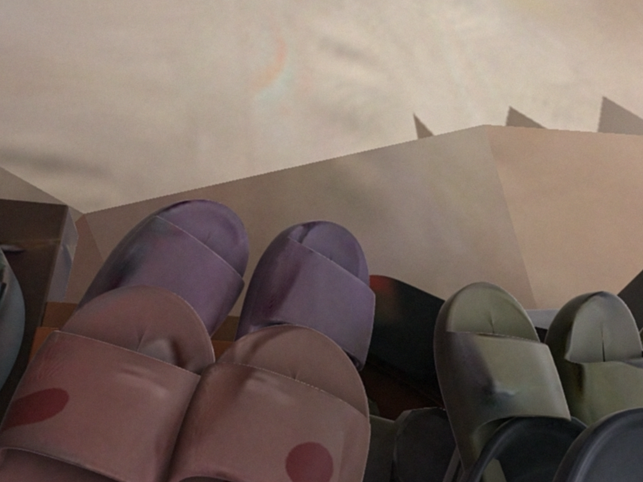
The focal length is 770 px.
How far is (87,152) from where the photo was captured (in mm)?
1686

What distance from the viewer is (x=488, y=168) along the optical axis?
1.784 m

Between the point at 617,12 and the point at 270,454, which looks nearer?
the point at 270,454

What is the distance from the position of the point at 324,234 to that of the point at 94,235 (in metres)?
1.085

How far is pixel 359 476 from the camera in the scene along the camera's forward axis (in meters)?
0.420

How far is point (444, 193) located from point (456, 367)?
4.244 ft

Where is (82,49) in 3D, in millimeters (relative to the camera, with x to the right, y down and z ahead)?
(-554, -445, 1824)

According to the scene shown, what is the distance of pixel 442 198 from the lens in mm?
1728

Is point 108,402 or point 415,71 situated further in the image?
point 415,71

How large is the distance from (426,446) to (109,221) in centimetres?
114.7

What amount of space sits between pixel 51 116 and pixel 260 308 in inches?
52.19

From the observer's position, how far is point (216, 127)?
175.6 centimetres

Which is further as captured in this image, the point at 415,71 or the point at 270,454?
the point at 415,71

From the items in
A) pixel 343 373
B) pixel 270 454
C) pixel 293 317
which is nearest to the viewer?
pixel 270 454

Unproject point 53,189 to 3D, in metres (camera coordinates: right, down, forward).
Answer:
(-0.557, -0.108, 1.632)

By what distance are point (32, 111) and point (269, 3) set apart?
0.641 m

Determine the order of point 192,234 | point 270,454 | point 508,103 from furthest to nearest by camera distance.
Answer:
point 508,103 > point 192,234 > point 270,454

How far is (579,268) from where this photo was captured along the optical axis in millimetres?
1677

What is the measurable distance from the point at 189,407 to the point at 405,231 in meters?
1.285

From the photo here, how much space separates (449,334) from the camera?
483 millimetres

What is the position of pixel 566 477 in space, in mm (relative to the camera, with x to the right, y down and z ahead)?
(119, 115, 368)

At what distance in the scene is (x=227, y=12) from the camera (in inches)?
76.02

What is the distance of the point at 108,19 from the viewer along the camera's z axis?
6.157ft
